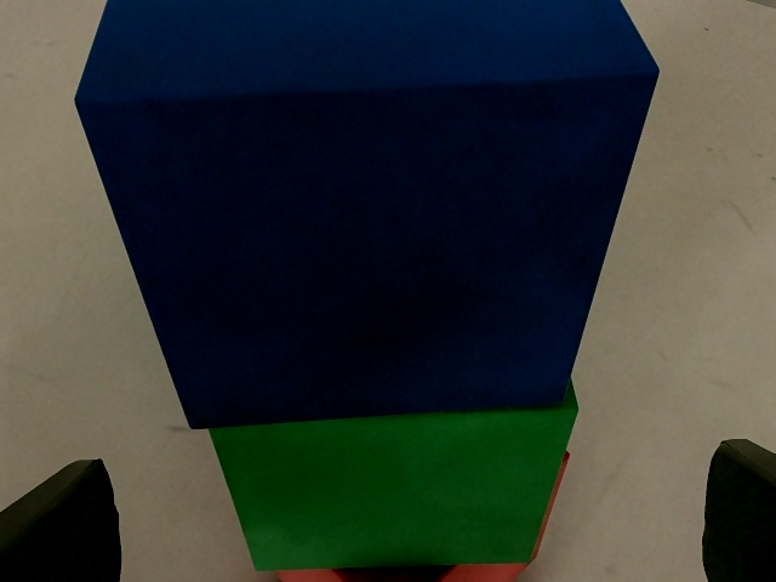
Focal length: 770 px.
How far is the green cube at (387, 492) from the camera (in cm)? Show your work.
True span ≈ 5.0 cm
Opposite edges: (236, 514), (560, 469)
Apparent span = √((560 - 236)² + (514 - 469)²) = 327 px
Distance from the camera = focal length × true span / apparent span = 770 × 5.0 / 327 = 11.8 cm
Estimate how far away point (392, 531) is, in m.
0.127
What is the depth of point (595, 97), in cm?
6.7
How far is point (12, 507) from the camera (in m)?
0.098
